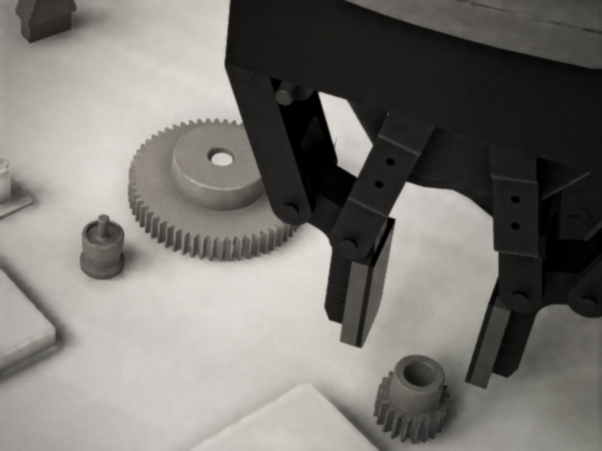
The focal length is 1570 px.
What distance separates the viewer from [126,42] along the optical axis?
24.02 inches

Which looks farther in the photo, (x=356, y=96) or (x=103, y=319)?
(x=103, y=319)

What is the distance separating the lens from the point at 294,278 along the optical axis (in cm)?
53.0

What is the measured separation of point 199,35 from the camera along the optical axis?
0.618m

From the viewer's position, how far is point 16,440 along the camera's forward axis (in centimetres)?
47.0

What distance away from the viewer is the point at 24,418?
0.476 metres

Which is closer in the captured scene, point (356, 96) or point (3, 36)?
point (356, 96)

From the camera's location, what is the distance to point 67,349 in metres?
0.497

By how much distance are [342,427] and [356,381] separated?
1.30 inches

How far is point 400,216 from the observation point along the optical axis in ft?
1.828

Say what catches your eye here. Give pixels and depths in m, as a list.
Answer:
- small dark cylinder (96, 262): 0.516 m
- small grey gear (416, 388): 0.474 m
- grey disc (240, 212): 0.535 m

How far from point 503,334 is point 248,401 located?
0.087m

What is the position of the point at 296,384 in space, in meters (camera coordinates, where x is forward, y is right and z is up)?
(0.497, -0.001, -0.051)

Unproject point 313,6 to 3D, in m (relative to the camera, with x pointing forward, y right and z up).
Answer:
(0.309, 0.002, 0.043)

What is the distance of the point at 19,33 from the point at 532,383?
24.4 cm

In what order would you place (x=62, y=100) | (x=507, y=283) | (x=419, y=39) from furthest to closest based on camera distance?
(x=62, y=100)
(x=507, y=283)
(x=419, y=39)

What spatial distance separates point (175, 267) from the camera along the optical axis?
528 millimetres

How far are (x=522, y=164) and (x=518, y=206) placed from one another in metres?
0.016
